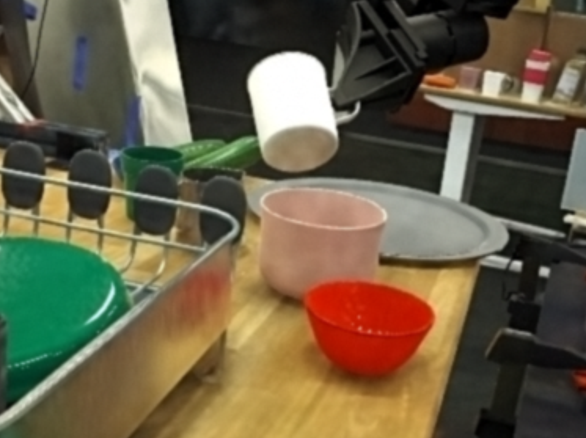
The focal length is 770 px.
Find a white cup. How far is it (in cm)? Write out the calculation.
Pixel: (305, 129)
Opposite edges: (293, 52), (318, 166)
Size in pixels = √((318 - 293)² + (166 - 52)²) = 117 px
Physical size ≈ 10.2 cm
Distance = focal length × physical size / size in pixels = 770 × 10.2 / 117 = 67.1 cm
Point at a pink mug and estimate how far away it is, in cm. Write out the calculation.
Pixel: (299, 240)
Opposite edges: (259, 240), (379, 248)
Size in pixels = √((379 - 259)² + (248 - 240)²) = 120 px
Physical size ≈ 11.9 cm
Distance = focal length × physical size / size in pixels = 770 × 11.9 / 120 = 76.4 cm
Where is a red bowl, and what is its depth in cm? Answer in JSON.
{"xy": [341, 321], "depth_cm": 69.0}
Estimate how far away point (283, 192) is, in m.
0.813
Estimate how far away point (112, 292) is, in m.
0.520
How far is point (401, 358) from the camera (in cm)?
62.4
